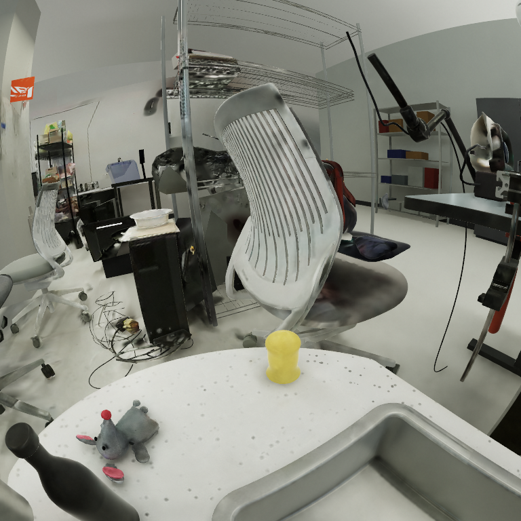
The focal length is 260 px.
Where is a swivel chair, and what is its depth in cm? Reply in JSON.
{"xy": [24, 409], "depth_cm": 55.3}
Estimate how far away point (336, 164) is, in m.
0.567
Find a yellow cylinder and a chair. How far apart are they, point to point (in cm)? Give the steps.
Yellow cylinder: pixel (282, 363), depth ~ 22.4 cm
Chair: pixel (297, 198), depth ~ 51.0 cm
Offset in the image plane ~ 22.4 cm
Depth offset = 51.0 - 22.4 = 28.6 cm
Total distance = sqrt(offset in the image plane**2 + depth offset**2) = sqrt(22.4**2 + 28.6**2) = 36.3 cm
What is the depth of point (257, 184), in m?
0.581
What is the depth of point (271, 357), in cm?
22.9
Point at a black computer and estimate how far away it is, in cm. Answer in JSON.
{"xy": [168, 302], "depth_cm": 112.5}
